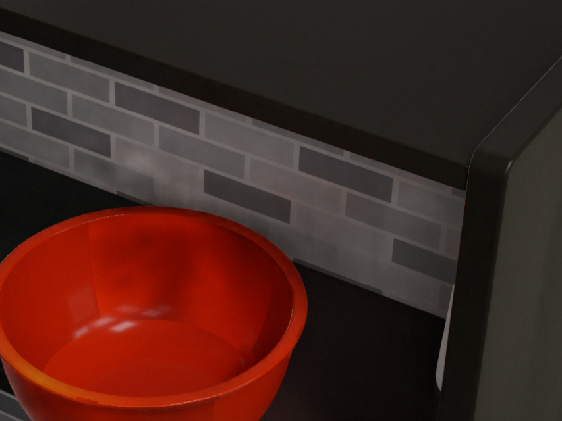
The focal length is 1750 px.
Measured from the camera, the red bowl at (187, 310) sits behind the spot at (539, 52) by 11.1 cm.
Comparing how far the spot at (108, 196) and the spot at (387, 147) are from the camera, the nearer is the spot at (387, 147).
The distance from the camera to the spot at (285, 140) is 71.1 cm.
The distance of the spot at (387, 147) from the red bowl at (187, 310) is about 18.1 cm.
The spot at (266, 348) has a depth from the camera of 65.9 cm.
